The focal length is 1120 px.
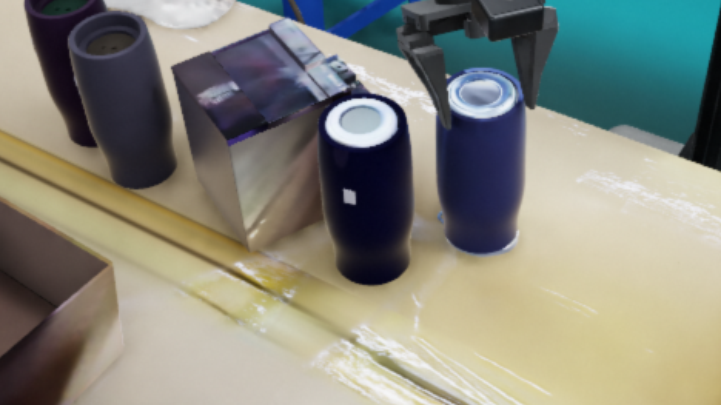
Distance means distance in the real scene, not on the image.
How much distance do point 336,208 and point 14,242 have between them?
305 mm

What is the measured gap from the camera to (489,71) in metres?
0.964

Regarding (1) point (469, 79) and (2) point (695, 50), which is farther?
(2) point (695, 50)

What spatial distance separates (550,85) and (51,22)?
145.2 cm

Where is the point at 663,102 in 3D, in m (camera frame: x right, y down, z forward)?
(0.612, -0.203, 2.276)

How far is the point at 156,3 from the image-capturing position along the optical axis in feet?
4.371

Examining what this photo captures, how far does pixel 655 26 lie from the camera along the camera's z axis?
244.7 centimetres

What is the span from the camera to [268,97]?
1001mm

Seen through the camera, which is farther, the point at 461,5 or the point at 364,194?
the point at 364,194

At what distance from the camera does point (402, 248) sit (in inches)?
39.66

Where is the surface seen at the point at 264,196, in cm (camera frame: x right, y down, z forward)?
(-8.8, -0.6, 102.2)

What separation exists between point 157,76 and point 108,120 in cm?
6.4

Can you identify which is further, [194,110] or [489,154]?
[194,110]

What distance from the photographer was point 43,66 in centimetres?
111.0

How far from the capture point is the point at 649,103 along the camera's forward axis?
7.466 feet

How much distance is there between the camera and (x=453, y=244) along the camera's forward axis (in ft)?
3.421

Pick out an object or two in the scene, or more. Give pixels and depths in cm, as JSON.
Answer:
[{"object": "dark blue round case", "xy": [467, 193], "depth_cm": 97.4}, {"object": "box", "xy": [274, 165], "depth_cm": 100.5}]

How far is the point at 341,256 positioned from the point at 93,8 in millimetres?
344
